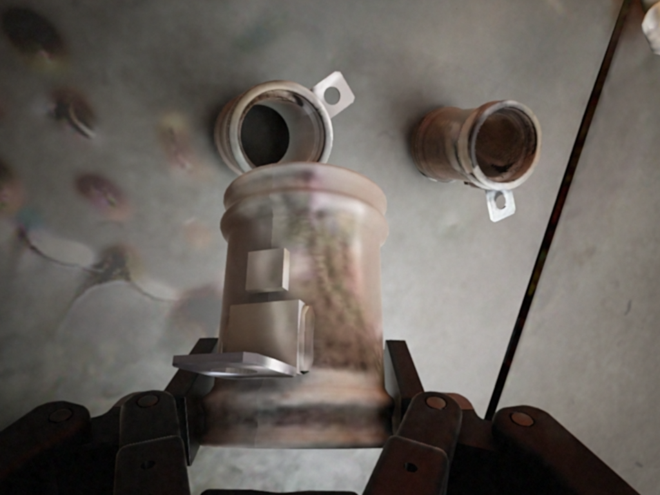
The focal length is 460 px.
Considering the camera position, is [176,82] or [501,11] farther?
[501,11]

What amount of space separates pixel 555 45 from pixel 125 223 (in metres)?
0.361

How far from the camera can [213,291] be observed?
0.332 metres

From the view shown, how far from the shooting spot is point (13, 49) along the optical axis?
266 millimetres

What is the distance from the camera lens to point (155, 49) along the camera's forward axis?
0.290 metres

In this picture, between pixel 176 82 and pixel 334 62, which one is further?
pixel 334 62

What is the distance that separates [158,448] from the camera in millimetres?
87

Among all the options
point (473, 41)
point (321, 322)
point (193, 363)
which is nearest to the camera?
point (193, 363)

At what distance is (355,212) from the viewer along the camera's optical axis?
0.139 metres

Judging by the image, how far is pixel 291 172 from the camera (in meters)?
0.138

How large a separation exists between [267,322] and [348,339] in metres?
0.022

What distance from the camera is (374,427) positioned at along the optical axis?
12.0 cm

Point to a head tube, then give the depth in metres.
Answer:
[312, 292], 0.126 metres

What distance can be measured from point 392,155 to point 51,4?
0.238m

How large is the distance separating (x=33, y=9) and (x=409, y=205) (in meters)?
0.275

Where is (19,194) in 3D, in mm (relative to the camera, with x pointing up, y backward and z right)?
(32, -282, -189)

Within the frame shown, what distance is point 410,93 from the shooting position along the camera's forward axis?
35.0 centimetres

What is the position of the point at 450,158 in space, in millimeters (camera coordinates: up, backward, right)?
(61, -314, 81)
